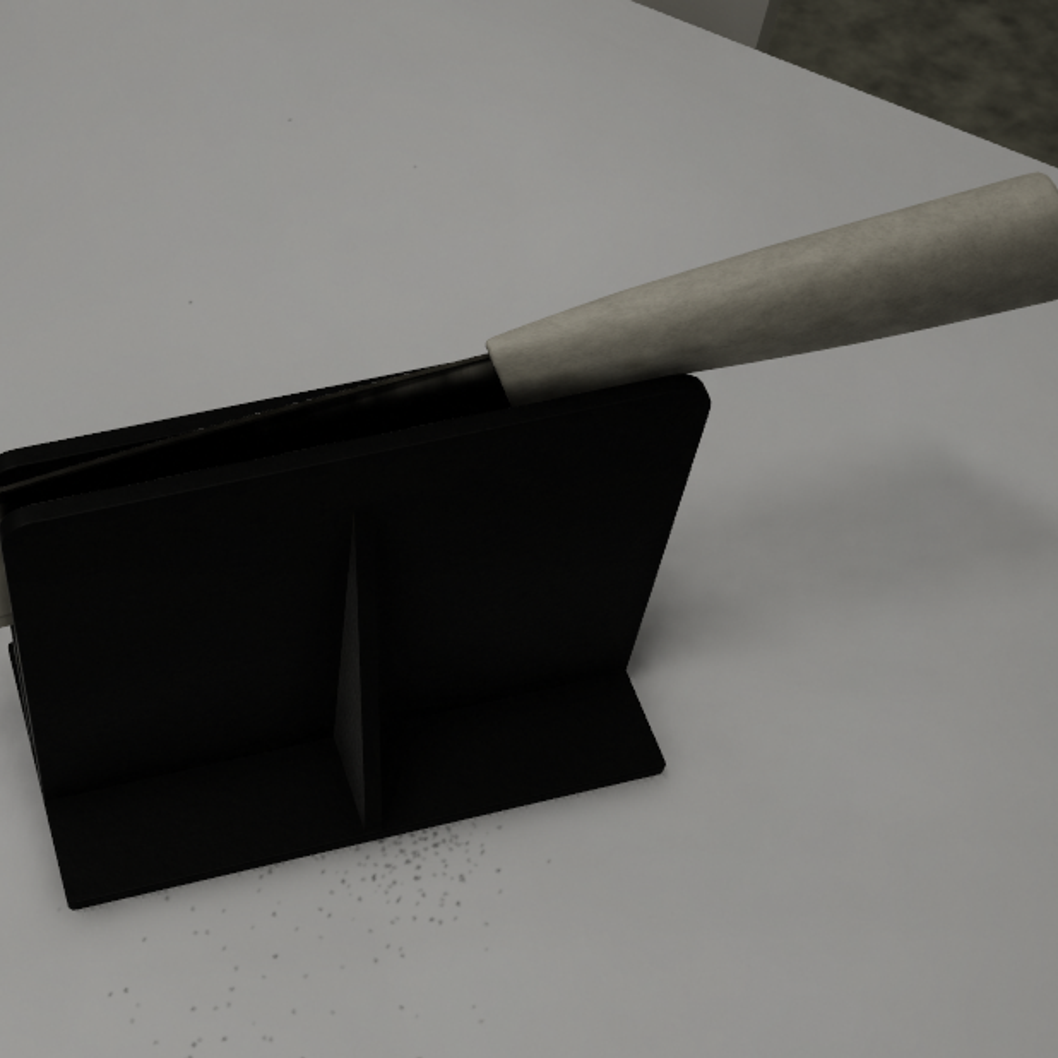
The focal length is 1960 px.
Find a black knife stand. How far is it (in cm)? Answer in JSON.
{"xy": [478, 661], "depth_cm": 49.7}
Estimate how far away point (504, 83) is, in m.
0.651
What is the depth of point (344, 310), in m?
0.596
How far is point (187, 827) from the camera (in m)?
0.496
